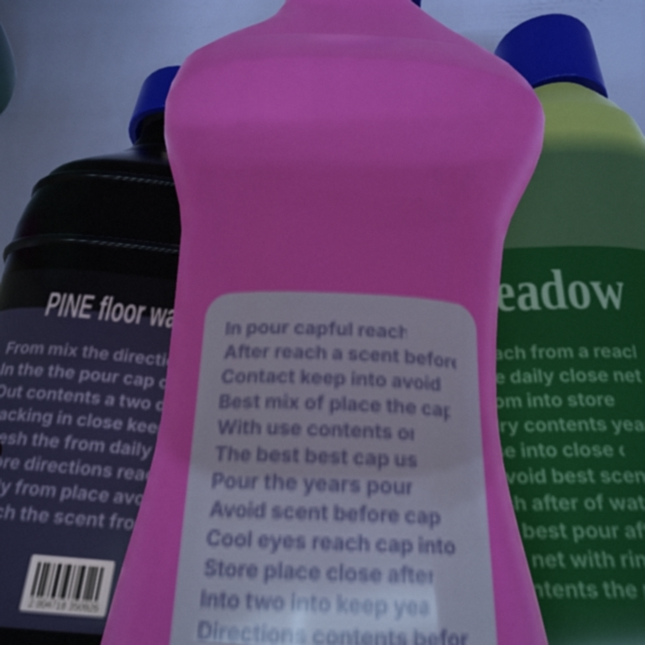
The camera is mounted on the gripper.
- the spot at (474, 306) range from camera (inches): 4
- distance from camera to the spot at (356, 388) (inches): 4
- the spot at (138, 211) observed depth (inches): 6
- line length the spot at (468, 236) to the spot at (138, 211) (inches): 3
